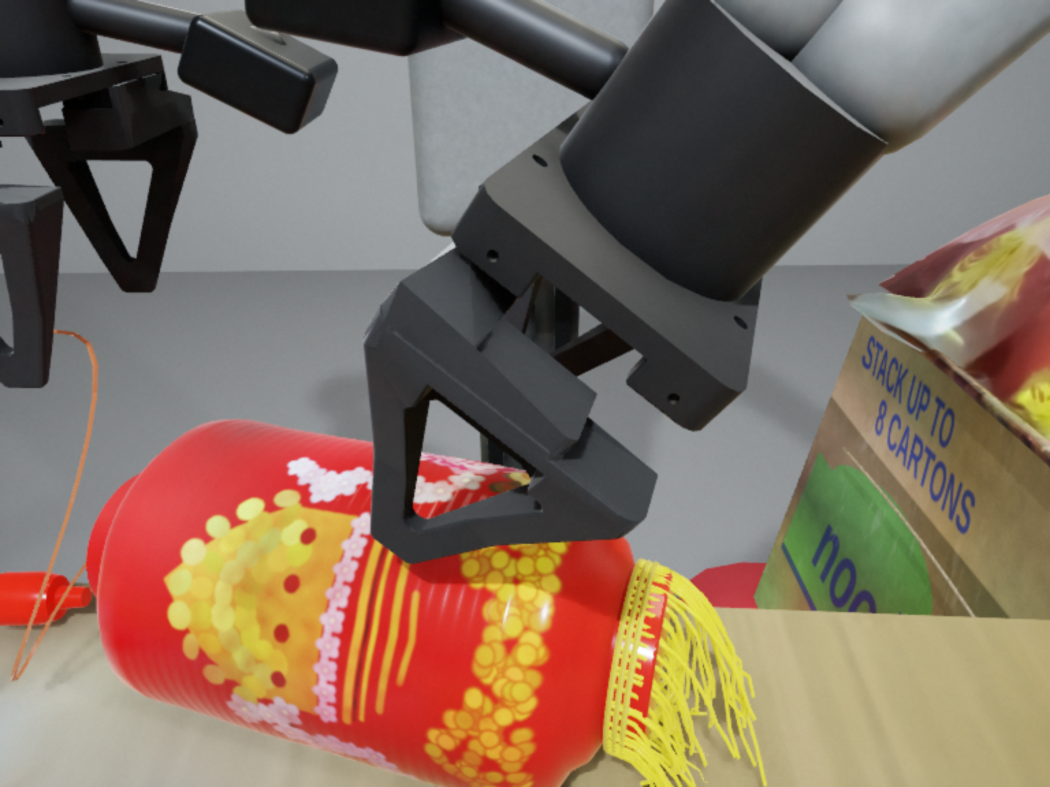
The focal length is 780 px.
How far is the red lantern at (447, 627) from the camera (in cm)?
25.8
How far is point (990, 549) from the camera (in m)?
0.409
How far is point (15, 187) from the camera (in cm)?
24.4
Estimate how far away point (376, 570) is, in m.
0.233
